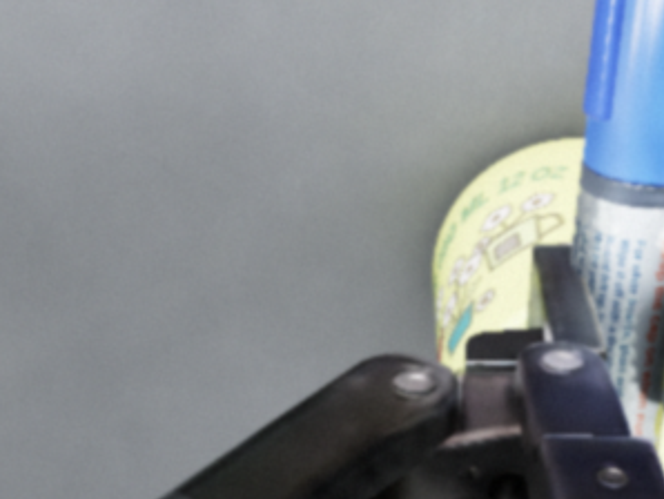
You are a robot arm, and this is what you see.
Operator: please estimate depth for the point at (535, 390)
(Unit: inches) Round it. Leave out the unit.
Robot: 5
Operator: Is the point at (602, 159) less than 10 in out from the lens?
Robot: yep
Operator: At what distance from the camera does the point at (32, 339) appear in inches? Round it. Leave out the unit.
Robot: 14
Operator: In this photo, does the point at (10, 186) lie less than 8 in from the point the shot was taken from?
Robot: nope
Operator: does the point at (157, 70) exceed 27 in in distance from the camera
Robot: nope
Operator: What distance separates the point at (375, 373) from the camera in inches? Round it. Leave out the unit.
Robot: 5
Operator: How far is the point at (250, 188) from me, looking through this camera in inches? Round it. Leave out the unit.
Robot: 12
